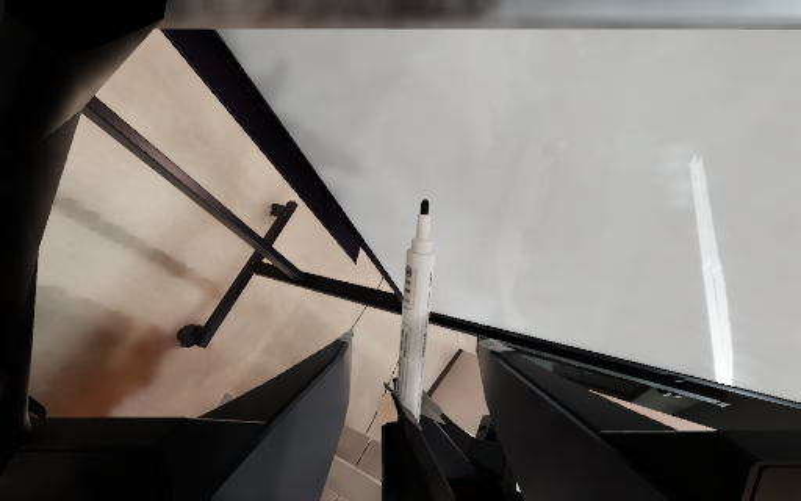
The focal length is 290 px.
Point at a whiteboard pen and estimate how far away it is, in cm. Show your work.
Location: (409, 373)
Edge pixels: (408, 409), (424, 199)
Apparent size = √((424 - 408)² + (409 - 199)²) = 211 px
True size ≈ 11.7 cm
Distance = focal length · true size / apparent size = 290 · 11.7 / 211 = 16.1 cm
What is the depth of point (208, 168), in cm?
84.6
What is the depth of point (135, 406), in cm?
75.3
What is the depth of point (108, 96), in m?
0.650
